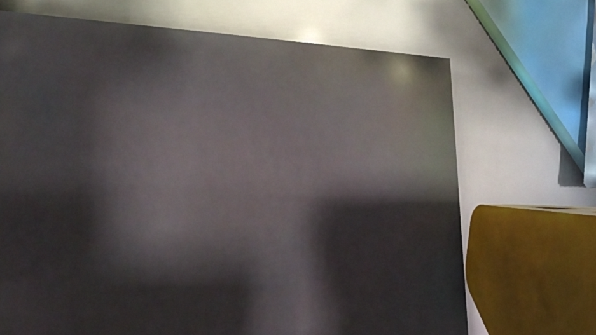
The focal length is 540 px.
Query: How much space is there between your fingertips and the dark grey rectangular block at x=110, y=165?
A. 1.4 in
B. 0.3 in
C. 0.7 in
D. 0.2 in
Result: C. 0.7 in
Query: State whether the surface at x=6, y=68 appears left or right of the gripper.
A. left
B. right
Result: A. left
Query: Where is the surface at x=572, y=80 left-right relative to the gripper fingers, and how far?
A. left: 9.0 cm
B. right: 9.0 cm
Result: B. right: 9.0 cm
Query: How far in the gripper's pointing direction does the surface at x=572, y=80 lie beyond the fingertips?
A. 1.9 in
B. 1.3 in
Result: A. 1.9 in
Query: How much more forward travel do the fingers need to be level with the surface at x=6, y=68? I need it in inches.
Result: 0.6 in.
